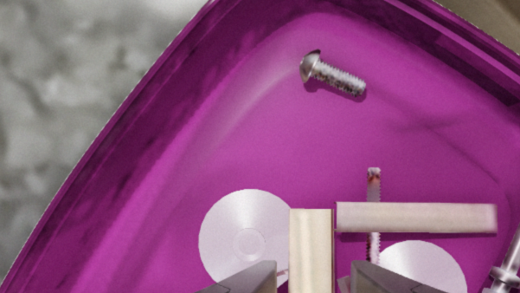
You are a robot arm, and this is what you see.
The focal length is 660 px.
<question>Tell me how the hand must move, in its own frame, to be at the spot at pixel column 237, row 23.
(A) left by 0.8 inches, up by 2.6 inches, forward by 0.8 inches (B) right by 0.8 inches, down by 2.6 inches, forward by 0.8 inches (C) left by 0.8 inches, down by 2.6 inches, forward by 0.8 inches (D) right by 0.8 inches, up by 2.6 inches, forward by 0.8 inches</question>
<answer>(A)</answer>
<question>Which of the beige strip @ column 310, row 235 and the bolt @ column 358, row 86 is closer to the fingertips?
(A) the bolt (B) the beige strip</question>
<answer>(B)</answer>
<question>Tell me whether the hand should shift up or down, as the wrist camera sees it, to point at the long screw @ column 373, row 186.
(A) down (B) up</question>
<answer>(B)</answer>
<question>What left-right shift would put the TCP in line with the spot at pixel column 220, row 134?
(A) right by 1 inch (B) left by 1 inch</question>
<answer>(B)</answer>
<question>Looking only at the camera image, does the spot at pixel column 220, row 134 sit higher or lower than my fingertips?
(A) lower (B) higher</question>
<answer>(B)</answer>
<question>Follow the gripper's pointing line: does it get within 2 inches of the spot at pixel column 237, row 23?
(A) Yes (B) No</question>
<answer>(B)</answer>
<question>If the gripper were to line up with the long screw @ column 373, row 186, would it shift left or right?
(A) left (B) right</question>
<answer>(B)</answer>
